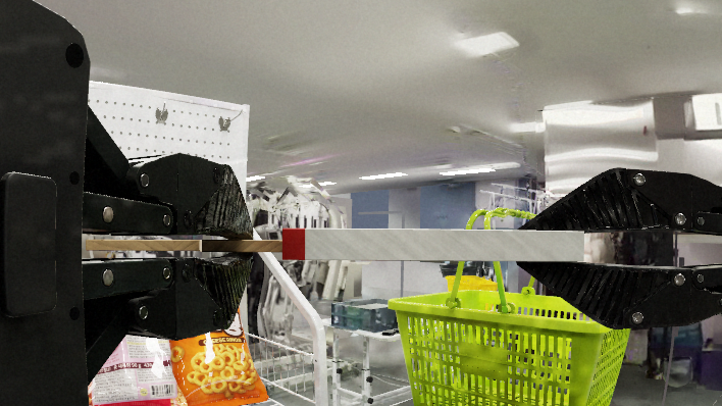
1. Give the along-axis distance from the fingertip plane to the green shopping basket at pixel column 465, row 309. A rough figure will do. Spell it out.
forty-one centimetres
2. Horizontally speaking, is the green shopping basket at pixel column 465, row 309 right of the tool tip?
yes
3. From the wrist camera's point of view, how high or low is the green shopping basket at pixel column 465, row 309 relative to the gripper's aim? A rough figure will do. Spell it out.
down by nine centimetres
